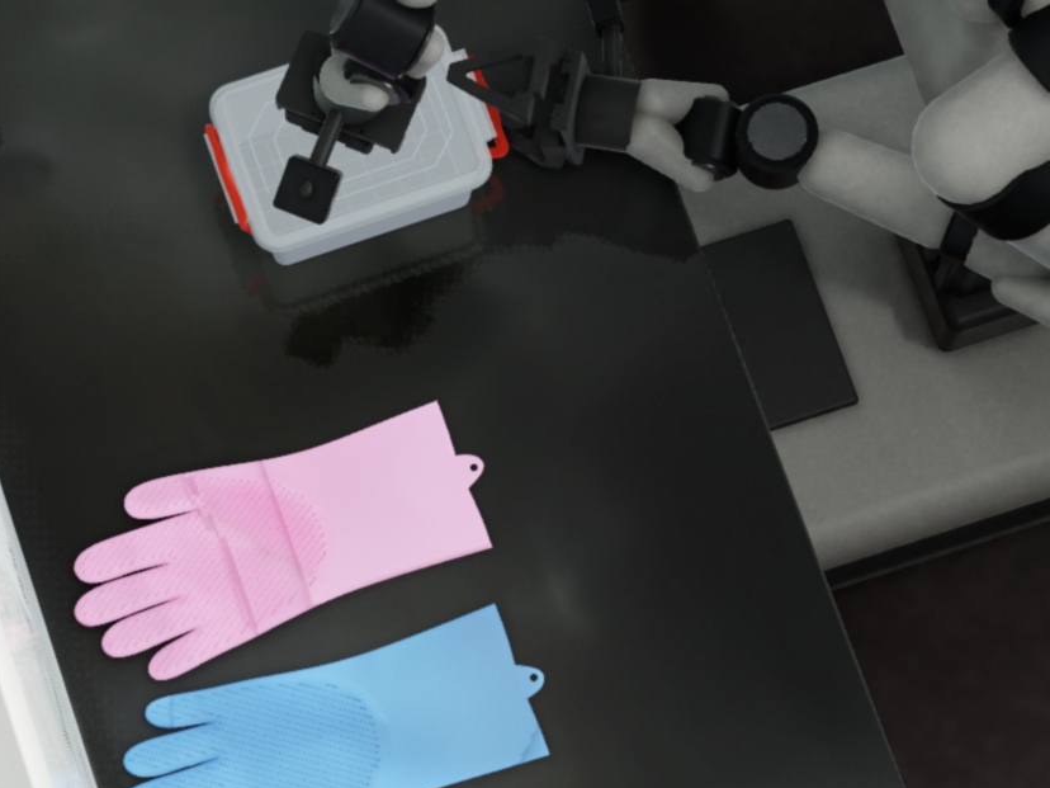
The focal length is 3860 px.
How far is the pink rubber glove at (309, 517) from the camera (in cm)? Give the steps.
Physical size ≈ 33.6 cm
Endpoints: (75, 614), (466, 454)
Size in the image = √((466 − 75)² + (614 − 454)²) = 422 px
Distance = focal length × physical size ÷ size in the image = 3860 × 33.6 ÷ 422 = 307.3 cm
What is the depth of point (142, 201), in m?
3.129
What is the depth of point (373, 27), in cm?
275.9
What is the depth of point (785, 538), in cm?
306.2
